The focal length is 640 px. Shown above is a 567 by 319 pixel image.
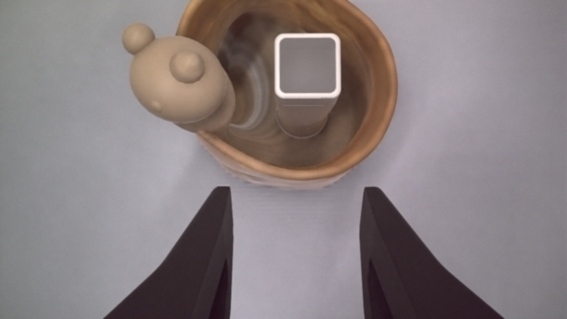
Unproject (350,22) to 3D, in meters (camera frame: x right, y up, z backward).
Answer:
(0.023, 0.047, -0.218)

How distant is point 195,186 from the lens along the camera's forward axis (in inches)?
11.07

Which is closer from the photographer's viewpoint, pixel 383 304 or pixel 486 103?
pixel 383 304

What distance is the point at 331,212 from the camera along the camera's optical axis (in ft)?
0.917

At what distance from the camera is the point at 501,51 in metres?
0.284

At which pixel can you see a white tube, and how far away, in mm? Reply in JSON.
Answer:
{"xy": [308, 71], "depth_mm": 203}

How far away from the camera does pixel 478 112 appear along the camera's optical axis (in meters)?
0.282

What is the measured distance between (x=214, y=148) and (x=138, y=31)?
45 mm

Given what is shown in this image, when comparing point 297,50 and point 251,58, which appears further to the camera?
point 251,58

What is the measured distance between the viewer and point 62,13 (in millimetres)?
288

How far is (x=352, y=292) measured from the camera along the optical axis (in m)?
0.277

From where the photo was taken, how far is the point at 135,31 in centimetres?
18.8

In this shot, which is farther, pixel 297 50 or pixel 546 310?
pixel 546 310

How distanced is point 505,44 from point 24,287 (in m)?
0.238

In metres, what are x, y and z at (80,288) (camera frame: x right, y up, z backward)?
(-0.089, -0.056, -0.279)

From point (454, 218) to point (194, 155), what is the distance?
11.7 centimetres

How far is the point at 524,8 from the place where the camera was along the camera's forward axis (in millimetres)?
285

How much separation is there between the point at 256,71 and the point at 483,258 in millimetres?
128
